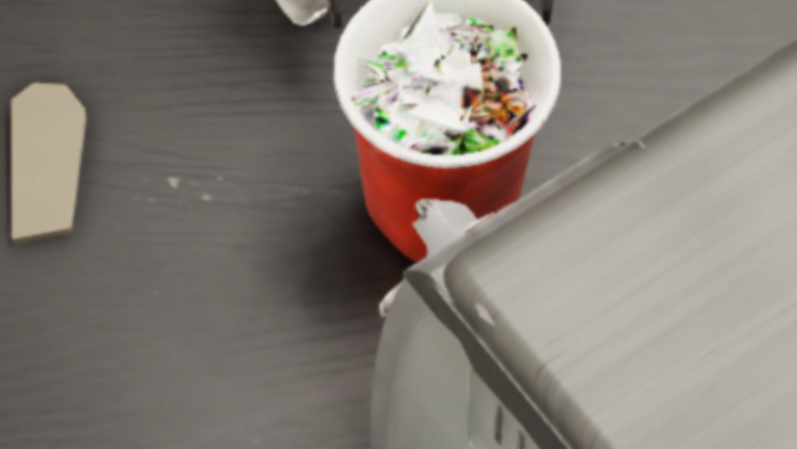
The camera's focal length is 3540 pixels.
I'm wondering whether the beige block is less wide than 0.01 m. Yes or no?
No

